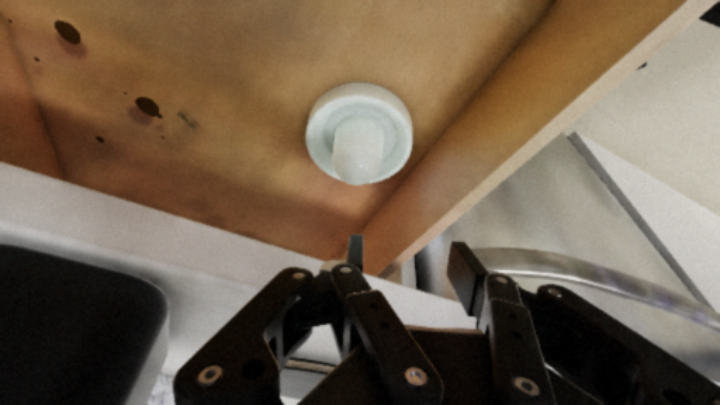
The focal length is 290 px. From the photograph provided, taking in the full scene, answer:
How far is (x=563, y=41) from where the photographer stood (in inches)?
7.19

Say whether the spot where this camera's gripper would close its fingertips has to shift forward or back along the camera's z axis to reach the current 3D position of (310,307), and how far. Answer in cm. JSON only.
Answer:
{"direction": "back", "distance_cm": 5.5}

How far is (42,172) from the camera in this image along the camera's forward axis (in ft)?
1.082

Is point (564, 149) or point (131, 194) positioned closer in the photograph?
point (131, 194)

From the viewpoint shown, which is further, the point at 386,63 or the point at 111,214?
the point at 386,63

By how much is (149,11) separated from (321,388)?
0.286 meters

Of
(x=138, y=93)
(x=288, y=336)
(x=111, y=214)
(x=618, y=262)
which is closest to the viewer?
(x=288, y=336)

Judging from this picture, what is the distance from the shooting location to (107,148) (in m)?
0.326

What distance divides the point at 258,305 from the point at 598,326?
11.0 cm

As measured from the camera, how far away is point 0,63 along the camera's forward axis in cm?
24.4

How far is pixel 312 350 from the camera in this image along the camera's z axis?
268mm

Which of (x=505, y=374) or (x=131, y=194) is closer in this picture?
(x=505, y=374)

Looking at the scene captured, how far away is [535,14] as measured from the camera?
209mm

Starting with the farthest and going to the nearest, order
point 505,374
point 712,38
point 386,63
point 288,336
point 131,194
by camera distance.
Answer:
1. point 712,38
2. point 131,194
3. point 386,63
4. point 288,336
5. point 505,374

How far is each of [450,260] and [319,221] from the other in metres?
0.258

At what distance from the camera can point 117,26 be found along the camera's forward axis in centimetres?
23.2

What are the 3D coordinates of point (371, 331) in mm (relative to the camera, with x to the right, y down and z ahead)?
(3, 35, 80)

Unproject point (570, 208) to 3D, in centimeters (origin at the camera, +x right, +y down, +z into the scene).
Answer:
(39.4, 1.2, 55.1)

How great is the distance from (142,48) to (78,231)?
165mm

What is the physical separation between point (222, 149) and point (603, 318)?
1.087 feet

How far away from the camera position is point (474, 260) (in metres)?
0.140

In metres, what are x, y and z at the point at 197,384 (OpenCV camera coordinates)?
(-0.037, 0.041, 0.066)

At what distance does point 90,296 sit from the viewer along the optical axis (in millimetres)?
157

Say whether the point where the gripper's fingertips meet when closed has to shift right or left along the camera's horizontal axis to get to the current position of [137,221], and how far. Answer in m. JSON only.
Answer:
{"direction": "left", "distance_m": 0.164}

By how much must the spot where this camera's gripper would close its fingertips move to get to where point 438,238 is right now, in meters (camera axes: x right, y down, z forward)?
(0.062, 0.012, 0.160)

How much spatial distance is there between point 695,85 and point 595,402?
4.418 feet

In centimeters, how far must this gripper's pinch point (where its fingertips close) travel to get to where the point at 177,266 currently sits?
13.7
